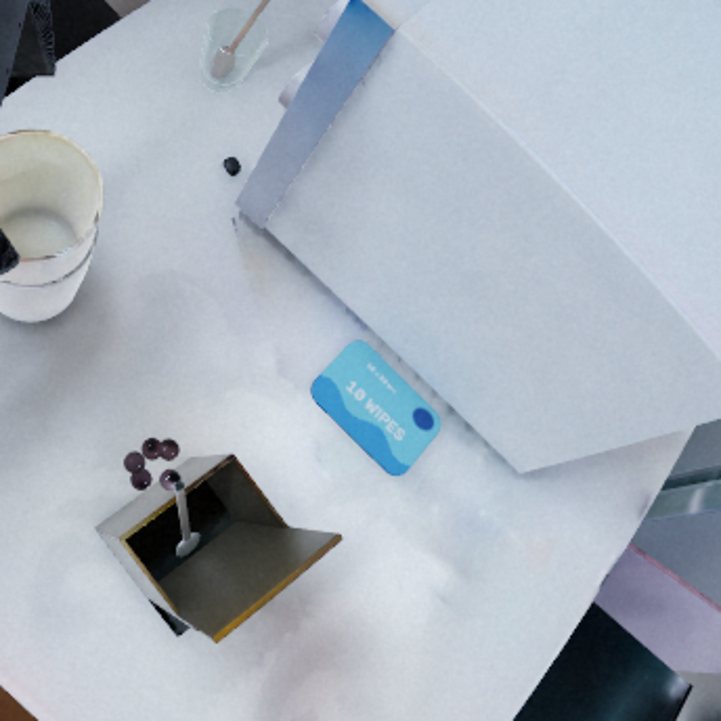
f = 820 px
**Question:** Can you measure the surface at (573, 715) to the dark open box @ (235, 575)?
**Answer:** 66.1 cm

**Question:** Work out which of the blue sachet @ (395, 434) and the dark open box @ (235, 575) is closer to the camera.
**Answer:** the dark open box

**Question:** So is the large white box @ (432, 170) further from the camera than 90 cm, would you say? True or false?
**Answer:** false

**Question:** Could you check if the surface at (495, 694) is closer to the camera than 83 cm? True or false?
**Answer:** true

**Question:** From this vantage point, how far off is the surface at (376, 413)?
**Answer:** 59.2 cm

**Question:** Which of the surface at (227, 617) or the surface at (198, 170) is the shorter distance from the camera?
**Answer:** the surface at (227, 617)

**Question:** Please identify which of the surface at (669, 19) and the surface at (573, 715) is nearest the camera.
**Answer:** the surface at (669, 19)

**Question:** Please tell me the depth of the surface at (552, 577) as seen from the camera.
**Answer:** 61.7 cm

